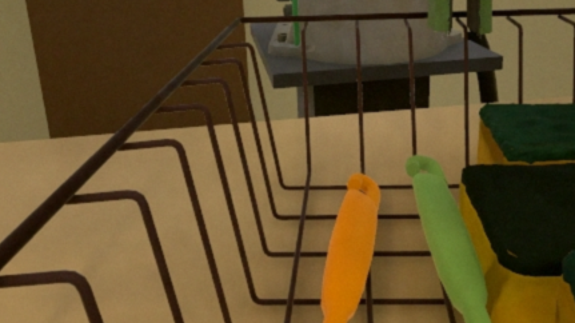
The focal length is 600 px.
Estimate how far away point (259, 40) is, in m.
0.604
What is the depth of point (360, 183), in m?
0.273
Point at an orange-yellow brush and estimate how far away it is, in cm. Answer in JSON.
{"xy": [360, 228], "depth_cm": 22.8}
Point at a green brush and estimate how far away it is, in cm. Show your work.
Position in the image: (459, 246)
Endpoints: (432, 256), (472, 242)
Apparent size = sqrt((472 - 432)^2 + (256 - 242)^2) = 42 px
Actual size ≈ 1.5 cm
Distance = focal length * actual size / apparent size = 600 * 1.5 / 42 = 21.4 cm
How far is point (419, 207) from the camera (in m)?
0.232
